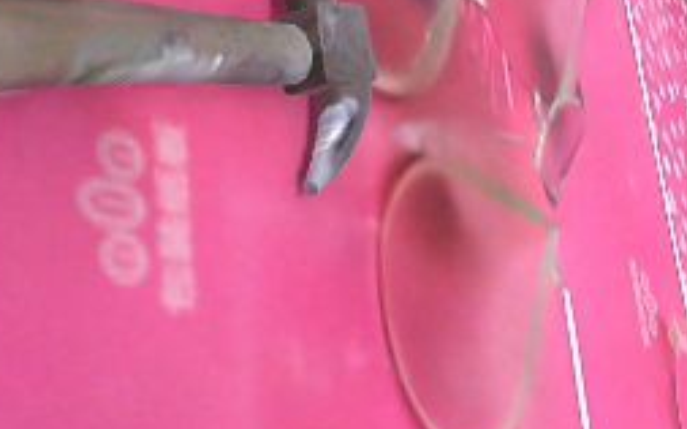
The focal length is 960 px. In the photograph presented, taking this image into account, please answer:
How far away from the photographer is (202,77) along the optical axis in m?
0.296

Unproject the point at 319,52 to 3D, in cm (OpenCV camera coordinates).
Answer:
(-0.9, -5.7, 33.6)

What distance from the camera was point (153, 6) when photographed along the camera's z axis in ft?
0.921

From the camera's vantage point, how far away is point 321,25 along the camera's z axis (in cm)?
33.8

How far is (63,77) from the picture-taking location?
252 millimetres

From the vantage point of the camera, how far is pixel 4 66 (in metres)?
0.231

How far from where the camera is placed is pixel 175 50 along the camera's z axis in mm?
281

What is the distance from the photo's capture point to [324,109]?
35.4 centimetres

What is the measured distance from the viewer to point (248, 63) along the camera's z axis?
30.8cm

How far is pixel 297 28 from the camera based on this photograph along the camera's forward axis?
0.335 m
